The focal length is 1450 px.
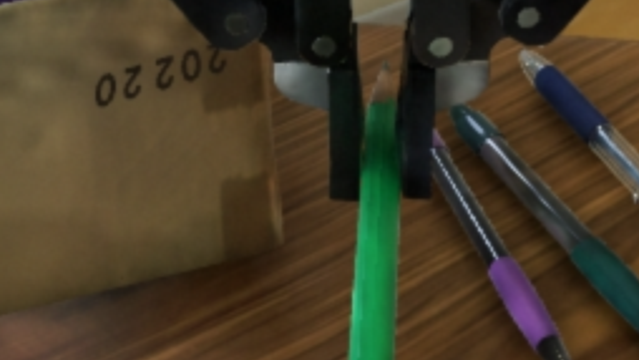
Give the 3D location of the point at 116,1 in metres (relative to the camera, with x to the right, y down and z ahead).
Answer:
(-0.054, -0.048, 0.388)

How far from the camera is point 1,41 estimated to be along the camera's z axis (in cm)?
38.4

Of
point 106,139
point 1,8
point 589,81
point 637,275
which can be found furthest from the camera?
point 589,81

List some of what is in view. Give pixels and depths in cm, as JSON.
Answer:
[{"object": "green pencil", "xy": [376, 356], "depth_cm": 28.4}, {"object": "clear blue pen", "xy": [607, 139], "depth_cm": 48.0}]

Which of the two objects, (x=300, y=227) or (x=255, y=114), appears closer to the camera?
(x=255, y=114)

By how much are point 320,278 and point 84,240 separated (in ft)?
0.237

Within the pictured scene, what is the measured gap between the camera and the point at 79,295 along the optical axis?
44.5 centimetres

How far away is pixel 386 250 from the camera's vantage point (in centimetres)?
31.0

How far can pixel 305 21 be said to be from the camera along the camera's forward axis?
0.997 feet

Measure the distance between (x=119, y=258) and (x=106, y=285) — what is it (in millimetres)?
11

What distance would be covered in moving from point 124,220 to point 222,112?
45mm

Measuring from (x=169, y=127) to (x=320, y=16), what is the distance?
0.124m

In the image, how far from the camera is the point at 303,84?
0.320m

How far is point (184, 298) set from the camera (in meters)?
0.443

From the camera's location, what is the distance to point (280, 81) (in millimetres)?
320

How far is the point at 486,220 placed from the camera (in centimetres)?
45.2

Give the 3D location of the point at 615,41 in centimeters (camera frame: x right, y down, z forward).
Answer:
(11.3, -5.3, 54.7)

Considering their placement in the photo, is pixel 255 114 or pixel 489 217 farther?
pixel 489 217
